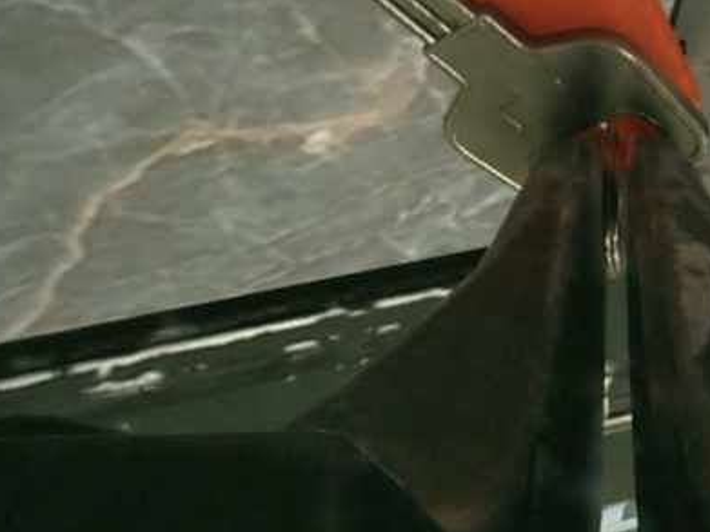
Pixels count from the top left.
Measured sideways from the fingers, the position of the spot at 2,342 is 120 mm left.
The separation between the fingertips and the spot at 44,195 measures 172 mm.
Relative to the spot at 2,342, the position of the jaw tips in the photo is higher.
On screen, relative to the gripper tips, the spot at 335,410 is lower.
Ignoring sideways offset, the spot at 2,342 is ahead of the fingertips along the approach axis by 56 mm.
